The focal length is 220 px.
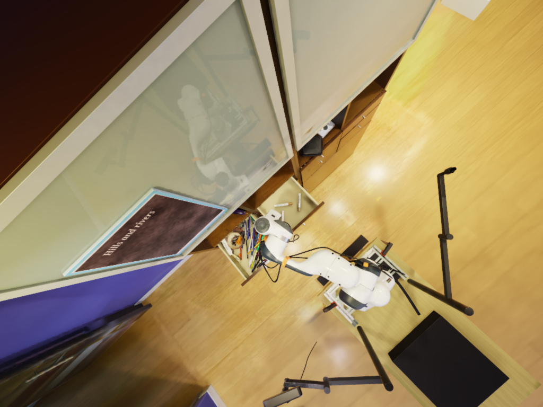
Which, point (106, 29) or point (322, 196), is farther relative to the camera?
point (322, 196)

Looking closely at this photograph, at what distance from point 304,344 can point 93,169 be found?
2466 millimetres

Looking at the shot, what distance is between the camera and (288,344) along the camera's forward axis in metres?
2.248

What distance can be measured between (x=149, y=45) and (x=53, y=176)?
0.223 meters

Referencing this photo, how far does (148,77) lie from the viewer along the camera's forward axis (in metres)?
0.294

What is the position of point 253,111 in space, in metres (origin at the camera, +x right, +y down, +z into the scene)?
(-0.043, -0.223, 0.531)

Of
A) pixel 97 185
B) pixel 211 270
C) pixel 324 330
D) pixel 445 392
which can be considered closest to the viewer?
pixel 97 185

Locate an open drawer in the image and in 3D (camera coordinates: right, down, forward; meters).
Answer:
[241,265], at (-0.200, 0.408, 1.442)

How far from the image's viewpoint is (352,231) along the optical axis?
2.269m

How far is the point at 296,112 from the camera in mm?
683

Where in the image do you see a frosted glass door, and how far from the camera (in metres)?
(126,174), 0.406 metres

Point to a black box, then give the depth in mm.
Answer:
(448, 360), 1327 mm

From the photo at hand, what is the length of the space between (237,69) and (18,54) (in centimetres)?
30.9

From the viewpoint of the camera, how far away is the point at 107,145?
33.6 cm

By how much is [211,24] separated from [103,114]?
18.8cm

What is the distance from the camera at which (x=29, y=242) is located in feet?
1.220

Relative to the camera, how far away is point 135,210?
0.490 m

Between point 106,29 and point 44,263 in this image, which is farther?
point 44,263

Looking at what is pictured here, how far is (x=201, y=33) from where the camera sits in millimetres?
298

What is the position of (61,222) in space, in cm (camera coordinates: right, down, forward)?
(-36.9, 3.4, 38.7)
